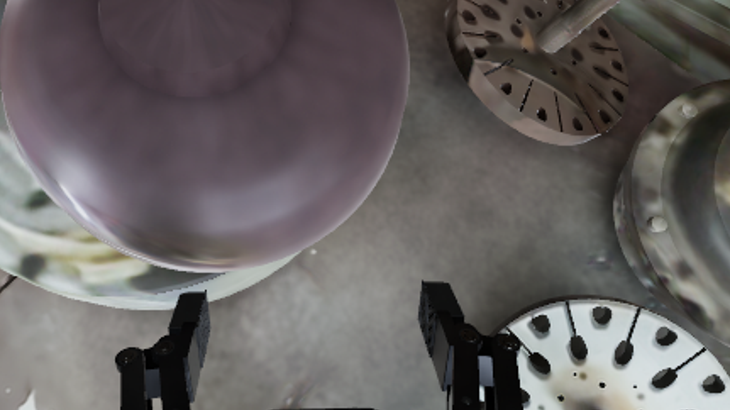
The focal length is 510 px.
Is the spot at column 302, row 7 higher or lower than the gripper's aim point in the wrist camera, and by what distance? No need to be exact. Answer in a sentence. Nudge it 3 in up.
Is the purple rounded shell at column 166, row 33 higher or lower than the gripper's aim point in the wrist camera, and by what distance? No need to be exact. Answer in a sentence. Nudge it 3 in up.
Exercise: find the lateral displacement from the fingertips to the purple rounded shell at column 166, row 33. No need to be exact. Tell me briefly. Best guess: 2 in left.
